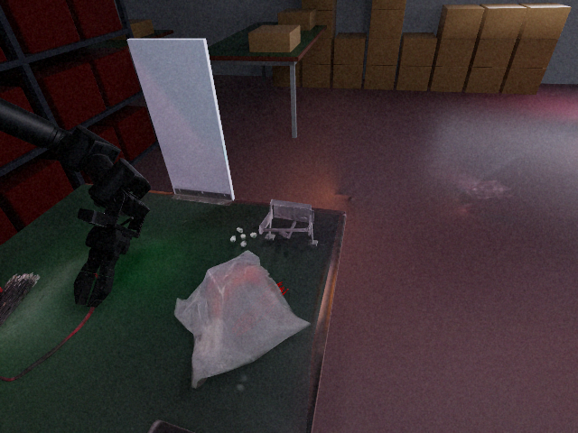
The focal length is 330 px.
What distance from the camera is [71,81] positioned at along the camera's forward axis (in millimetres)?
2166

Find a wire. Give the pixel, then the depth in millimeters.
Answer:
[69, 336], 747 millimeters

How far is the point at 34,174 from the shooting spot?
2.002 m

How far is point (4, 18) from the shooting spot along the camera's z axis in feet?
5.649

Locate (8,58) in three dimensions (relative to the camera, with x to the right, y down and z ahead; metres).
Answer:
(-1.548, -0.875, 1.845)

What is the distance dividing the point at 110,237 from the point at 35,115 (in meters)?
0.492

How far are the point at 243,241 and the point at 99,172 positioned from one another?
426 mm

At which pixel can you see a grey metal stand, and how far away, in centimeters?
(291,211), 90.3 centimeters

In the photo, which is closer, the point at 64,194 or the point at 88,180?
the point at 64,194

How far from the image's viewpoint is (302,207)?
2.895 feet

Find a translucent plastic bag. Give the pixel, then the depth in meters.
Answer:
(262, 317), 0.713 meters

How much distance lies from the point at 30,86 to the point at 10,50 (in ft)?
0.617

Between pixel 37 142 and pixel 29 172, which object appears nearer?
pixel 37 142

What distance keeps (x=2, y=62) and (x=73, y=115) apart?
478 millimetres

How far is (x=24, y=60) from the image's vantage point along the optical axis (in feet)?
6.046

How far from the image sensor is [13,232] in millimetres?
1905

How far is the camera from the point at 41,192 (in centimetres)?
205.0

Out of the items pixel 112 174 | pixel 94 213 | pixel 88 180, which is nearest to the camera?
pixel 94 213

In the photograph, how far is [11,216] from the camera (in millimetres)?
1947

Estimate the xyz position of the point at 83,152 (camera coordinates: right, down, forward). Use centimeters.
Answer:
(-62.1, -19.2, 101.0)
